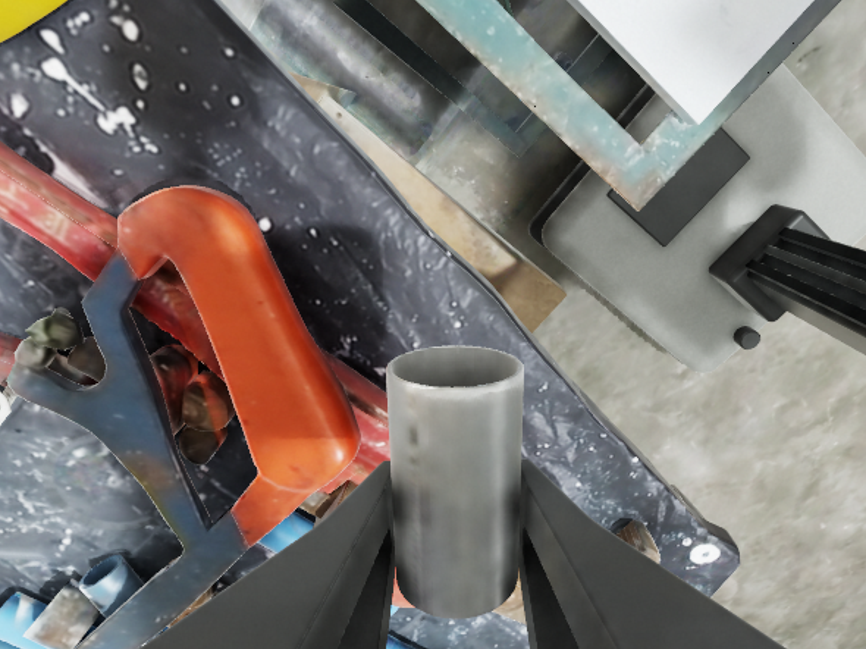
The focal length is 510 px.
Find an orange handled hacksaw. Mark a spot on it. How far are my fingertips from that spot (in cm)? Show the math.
Where the fingertips would meet: at (456, 482), depth ≈ 11.6 cm
Orange handled hacksaw: at (229, 257), depth ≈ 17.4 cm
Ahead = object depth − fingertip depth = 17.4 − 11.6 = 5.8 cm
Right of the fingertips ≈ -7.8 cm
Down from the fingertips ≈ -6.1 cm
Distance = √(ahead² + right² + down²) = √(5.8² + (-7.8)² + (-6.1)²) = 11.5 cm
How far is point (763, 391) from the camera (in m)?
1.27
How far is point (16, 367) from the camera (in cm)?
19.9
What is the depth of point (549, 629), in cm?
9.2
